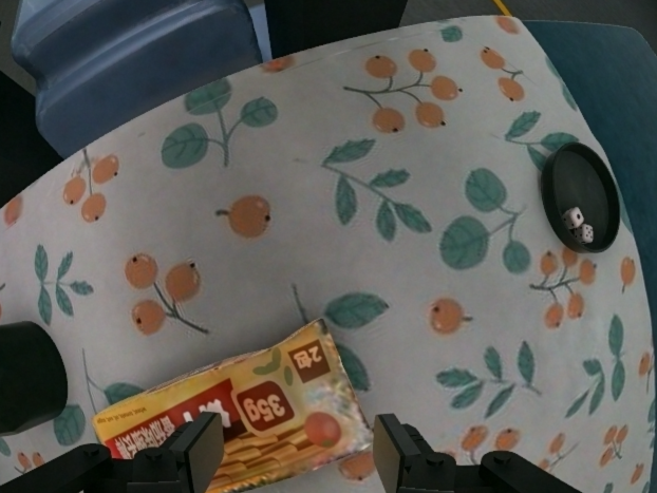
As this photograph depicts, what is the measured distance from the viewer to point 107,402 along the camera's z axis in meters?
0.16

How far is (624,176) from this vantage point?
21.0cm

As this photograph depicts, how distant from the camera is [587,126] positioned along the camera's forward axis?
211 mm

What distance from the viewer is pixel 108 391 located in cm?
16.0

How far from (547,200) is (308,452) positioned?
8.50 inches

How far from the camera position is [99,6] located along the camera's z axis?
7.41 inches

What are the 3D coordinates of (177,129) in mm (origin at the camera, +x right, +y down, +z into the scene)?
(-95, -76, 184)

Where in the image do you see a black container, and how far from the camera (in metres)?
(27, 371), 0.124 metres

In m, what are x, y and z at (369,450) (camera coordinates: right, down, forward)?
(0.026, 0.122, 0.168)

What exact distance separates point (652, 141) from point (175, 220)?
0.47 meters

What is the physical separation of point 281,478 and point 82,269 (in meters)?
0.17

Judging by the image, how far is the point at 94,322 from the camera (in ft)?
0.54

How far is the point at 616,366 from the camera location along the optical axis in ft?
0.61

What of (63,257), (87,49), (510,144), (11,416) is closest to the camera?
(11,416)

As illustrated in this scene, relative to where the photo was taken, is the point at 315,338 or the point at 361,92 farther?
the point at 361,92

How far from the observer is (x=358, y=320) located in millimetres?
177

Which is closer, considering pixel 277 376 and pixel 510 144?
pixel 277 376

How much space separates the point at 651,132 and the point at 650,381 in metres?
0.27
